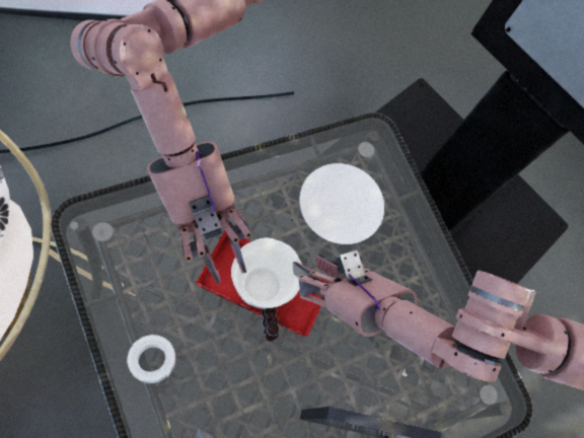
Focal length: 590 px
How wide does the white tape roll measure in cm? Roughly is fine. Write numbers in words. Seven centimetres
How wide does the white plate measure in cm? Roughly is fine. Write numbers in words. Fifteen centimetres
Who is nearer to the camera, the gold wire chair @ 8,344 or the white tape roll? The white tape roll
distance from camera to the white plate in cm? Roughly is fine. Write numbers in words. One hundred five centimetres
